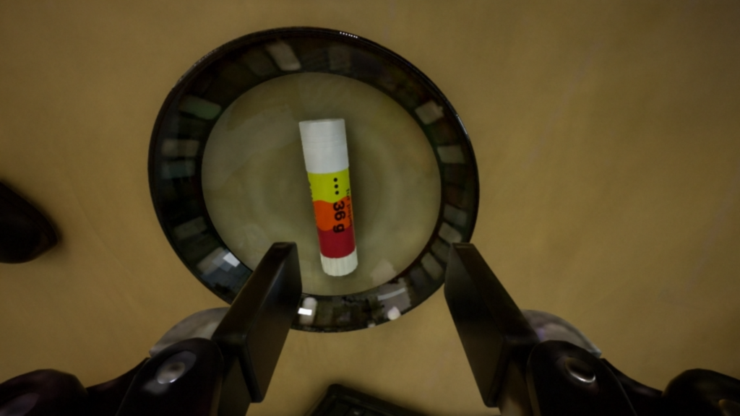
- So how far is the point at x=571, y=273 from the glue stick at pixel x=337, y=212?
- 0.244 m.
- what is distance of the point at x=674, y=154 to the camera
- 0.205 m.
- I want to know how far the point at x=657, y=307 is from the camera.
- 0.271 m.
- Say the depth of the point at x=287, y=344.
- 0.286 m.
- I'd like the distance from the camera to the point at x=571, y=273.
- 0.252 m.
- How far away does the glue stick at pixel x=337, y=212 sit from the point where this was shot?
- 0.175 m.
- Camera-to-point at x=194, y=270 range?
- 0.173 m.
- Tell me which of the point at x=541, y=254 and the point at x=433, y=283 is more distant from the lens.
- The point at x=541, y=254.
